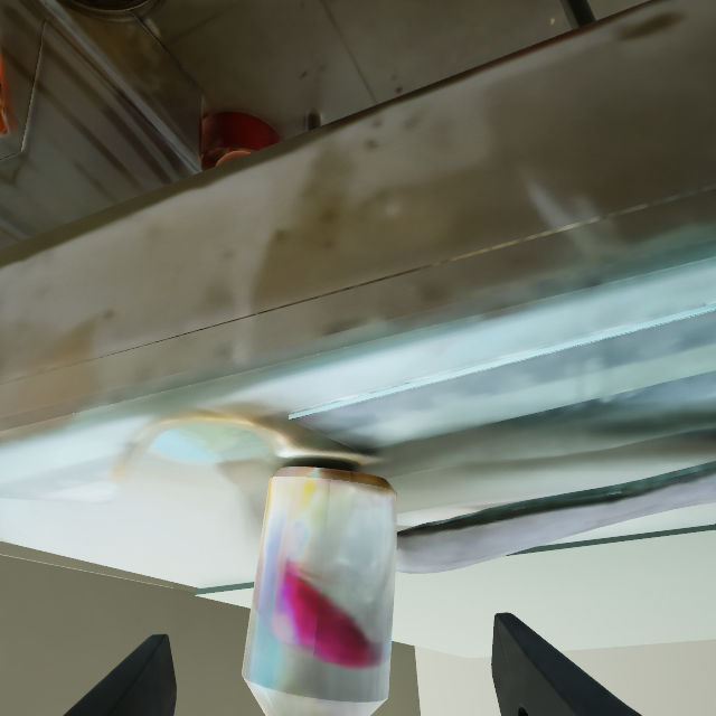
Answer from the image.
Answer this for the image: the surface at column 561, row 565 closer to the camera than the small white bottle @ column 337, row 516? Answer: No
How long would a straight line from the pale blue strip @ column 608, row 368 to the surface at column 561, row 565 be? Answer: 156 mm
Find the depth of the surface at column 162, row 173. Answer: 798 mm
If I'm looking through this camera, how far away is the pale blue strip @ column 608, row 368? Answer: 85 mm
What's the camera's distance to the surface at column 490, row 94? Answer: 95 mm
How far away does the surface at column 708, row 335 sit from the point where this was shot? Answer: 78 mm
